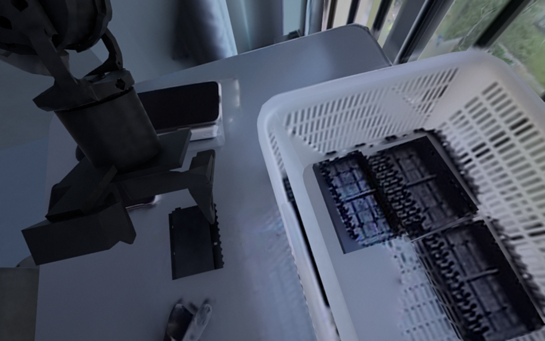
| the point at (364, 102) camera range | 29.9 centimetres |
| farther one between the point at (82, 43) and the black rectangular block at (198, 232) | the black rectangular block at (198, 232) |
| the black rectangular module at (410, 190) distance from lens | 32.8 centimetres |
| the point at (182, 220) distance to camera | 33.5 centimetres |
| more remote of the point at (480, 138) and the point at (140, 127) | the point at (480, 138) |
